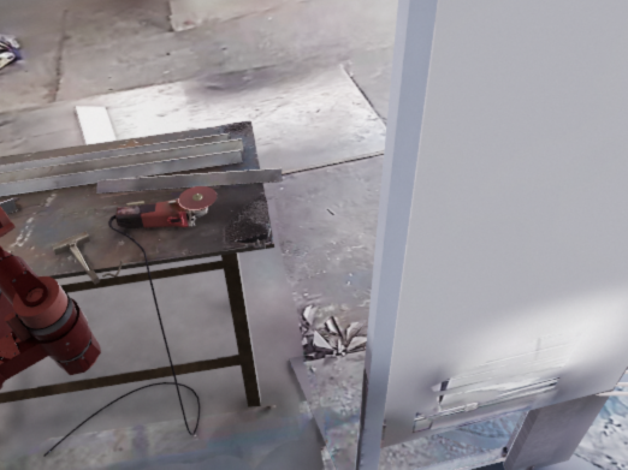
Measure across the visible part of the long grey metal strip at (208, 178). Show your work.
Actual size ≈ 56.2 cm
Endpoints: (97, 186), (281, 174)
Size in pixels = √((281 - 97)² + (186 - 174)²) = 184 px
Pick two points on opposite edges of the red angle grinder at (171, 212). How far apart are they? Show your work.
Actual size ≈ 27.7 cm
Endpoints: (120, 226), (215, 200)
Size in pixels = √((215 - 120)² + (226 - 200)²) = 98 px
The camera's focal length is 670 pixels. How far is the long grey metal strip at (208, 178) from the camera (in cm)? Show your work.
Distance from the camera = focal length · actual size / size in pixels = 670 · 56.2 / 184 = 204.6 cm
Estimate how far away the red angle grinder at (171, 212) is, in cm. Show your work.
Distance from the camera = focal length · actual size / size in pixels = 670 · 27.7 / 98 = 189.4 cm
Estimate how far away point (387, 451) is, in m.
2.096
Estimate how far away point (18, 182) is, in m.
2.108
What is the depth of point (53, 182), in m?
2.102
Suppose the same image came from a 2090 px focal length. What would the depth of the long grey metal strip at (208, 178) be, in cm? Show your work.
Distance from the camera = focal length · actual size / size in pixels = 2090 · 56.2 / 184 = 638.4 cm
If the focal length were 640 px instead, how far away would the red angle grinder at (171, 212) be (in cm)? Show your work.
Distance from the camera = focal length · actual size / size in pixels = 640 · 27.7 / 98 = 180.9 cm
